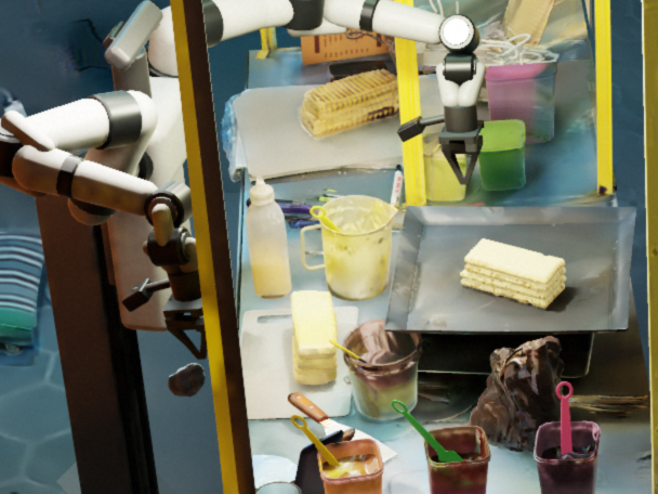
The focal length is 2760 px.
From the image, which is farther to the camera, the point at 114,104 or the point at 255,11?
the point at 255,11

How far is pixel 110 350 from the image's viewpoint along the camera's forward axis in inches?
189.07

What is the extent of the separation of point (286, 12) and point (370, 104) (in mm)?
650

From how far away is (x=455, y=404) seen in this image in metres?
4.583

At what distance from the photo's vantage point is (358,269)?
190.08 inches

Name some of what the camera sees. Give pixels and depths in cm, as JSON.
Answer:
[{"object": "yellowish plastic jug", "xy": [362, 217], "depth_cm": 491.4}, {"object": "green plastic container", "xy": [491, 165], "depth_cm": 511.9}, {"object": "squeeze bottle", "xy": [266, 230], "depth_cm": 482.0}, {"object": "pink utensil", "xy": [568, 447], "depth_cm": 426.4}, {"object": "grey rectangular tray", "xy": [435, 251], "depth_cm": 474.6}]

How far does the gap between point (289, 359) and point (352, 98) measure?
777mm

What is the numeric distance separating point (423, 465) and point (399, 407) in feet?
0.449

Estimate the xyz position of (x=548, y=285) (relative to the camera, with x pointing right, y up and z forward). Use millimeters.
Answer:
(361, -63, 4550)

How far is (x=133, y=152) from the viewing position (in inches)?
173.50

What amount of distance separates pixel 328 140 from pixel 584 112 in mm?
505

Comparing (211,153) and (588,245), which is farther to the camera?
(588,245)

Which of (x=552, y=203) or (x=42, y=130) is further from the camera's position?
(x=552, y=203)

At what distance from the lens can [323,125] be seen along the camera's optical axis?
5.315 meters

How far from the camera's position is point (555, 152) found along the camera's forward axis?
206.92 inches

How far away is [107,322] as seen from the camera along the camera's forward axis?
15.664 feet

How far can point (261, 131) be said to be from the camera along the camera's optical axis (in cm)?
538.7

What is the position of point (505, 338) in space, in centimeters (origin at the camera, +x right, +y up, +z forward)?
(29.4, -15.2, 458.4)
